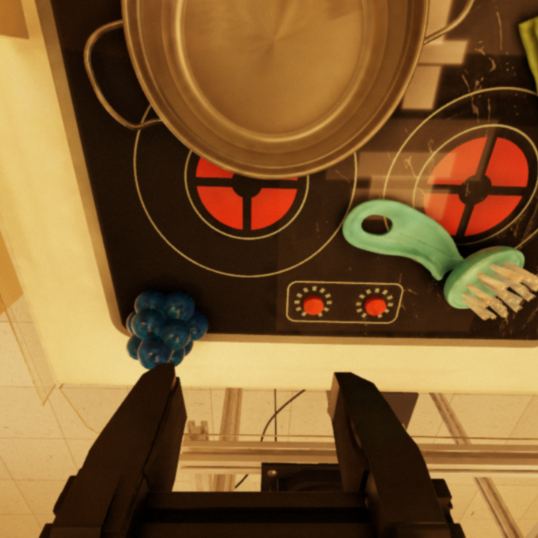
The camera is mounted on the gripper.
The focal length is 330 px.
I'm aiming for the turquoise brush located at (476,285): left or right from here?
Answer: right
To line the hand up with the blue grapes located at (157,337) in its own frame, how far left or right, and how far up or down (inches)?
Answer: 2 left and 1 down
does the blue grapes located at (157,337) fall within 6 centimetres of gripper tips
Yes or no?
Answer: No
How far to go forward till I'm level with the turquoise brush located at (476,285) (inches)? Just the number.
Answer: 2
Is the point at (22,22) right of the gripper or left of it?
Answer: left
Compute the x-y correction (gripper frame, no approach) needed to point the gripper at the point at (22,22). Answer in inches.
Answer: 4 left and 5 up
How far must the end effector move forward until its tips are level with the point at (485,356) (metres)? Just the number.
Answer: 0.08
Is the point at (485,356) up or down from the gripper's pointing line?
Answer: down
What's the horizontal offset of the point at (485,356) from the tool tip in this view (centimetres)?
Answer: 15 right
